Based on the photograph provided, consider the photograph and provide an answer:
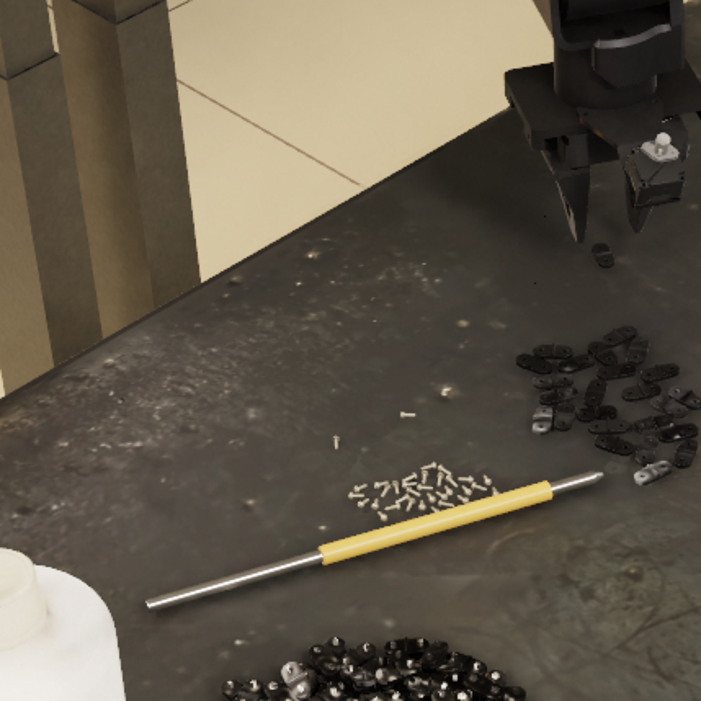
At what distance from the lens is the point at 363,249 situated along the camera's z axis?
1621 mm

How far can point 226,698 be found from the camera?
4.396ft

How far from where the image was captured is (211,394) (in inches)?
59.99

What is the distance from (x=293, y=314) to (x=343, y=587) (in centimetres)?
23.1

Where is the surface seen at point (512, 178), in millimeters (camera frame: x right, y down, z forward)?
(98, -104, 1668)

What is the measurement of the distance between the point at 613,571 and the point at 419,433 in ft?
0.49

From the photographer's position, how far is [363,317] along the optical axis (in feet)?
5.15

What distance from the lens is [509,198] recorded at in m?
1.65

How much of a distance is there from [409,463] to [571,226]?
200mm

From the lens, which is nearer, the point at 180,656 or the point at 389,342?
the point at 180,656

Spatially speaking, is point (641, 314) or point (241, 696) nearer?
point (241, 696)

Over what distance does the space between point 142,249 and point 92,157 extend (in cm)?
7.6

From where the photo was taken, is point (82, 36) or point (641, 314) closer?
point (641, 314)

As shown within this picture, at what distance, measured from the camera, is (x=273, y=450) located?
1483mm

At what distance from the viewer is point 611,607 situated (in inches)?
54.03

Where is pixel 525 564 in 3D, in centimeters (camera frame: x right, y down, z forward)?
(8.9, 10.9, 140.0)

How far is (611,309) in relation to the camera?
156.1 cm
